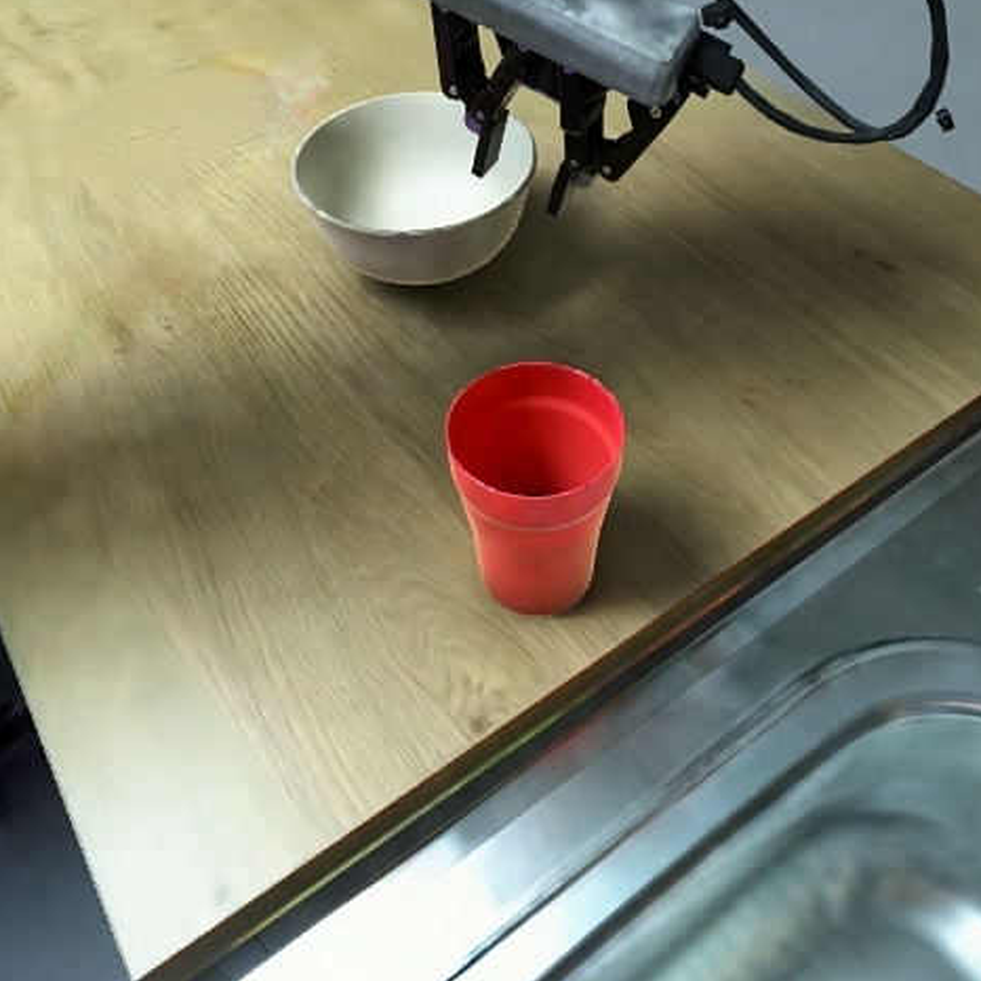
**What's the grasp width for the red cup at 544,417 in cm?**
about 6.2 centimetres

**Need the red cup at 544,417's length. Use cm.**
about 12.0 centimetres

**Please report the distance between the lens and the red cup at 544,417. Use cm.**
about 44.2 centimetres

